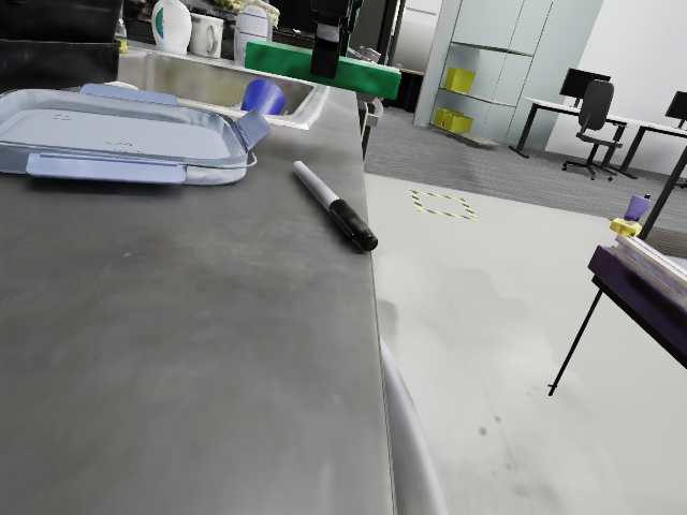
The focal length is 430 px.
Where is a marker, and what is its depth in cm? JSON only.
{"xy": [309, 179], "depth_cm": 29.8}
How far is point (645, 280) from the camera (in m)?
0.482
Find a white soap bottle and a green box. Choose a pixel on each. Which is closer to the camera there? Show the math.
White soap bottle: at (171, 15), depth ≈ 93.9 cm
Green box: at (292, 56), depth ≈ 35.0 cm
Depths: 35.0 < 93.9
Closer: green box
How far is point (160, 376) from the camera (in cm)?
12.8
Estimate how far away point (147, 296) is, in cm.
16.2
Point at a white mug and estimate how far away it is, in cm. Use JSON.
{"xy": [209, 40], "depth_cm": 105.0}
